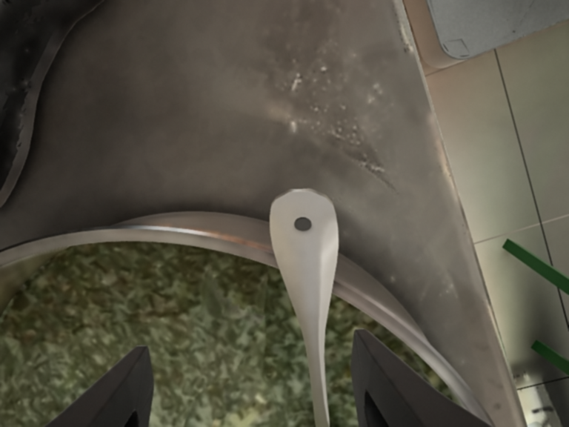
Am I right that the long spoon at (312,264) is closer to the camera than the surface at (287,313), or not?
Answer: yes
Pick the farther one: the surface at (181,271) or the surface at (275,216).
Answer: the surface at (181,271)
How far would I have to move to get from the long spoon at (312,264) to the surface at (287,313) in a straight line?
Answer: 12.9cm
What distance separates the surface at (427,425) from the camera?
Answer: 6.8cm
